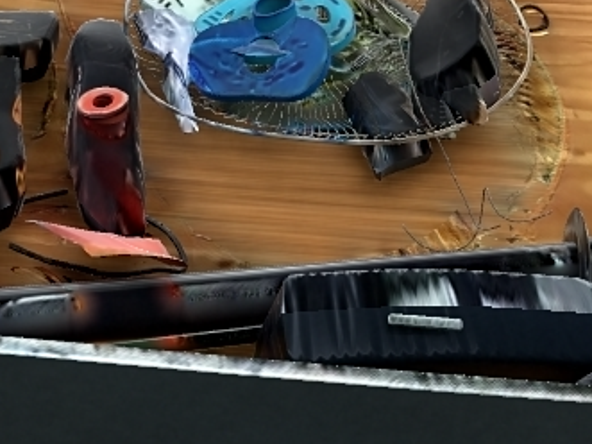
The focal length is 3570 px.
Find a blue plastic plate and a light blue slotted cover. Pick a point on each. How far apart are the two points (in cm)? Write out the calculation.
Blue plastic plate: pixel (220, 77), depth ≈ 306.5 cm
Light blue slotted cover: pixel (272, 8), depth ≈ 311.5 cm
Difference in the image plane ≈ 7.4 cm
Depth difference = 311.5 - 306.5 = 5.0 cm
Total distance = √(difference in the image plane² + depth difference²) = √(7.4² + 5.0²) = 8.9 cm
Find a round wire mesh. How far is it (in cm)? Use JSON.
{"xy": [165, 25], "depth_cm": 313.5}
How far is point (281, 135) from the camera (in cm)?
303.1
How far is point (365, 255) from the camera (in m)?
3.011
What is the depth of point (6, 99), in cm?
304.5
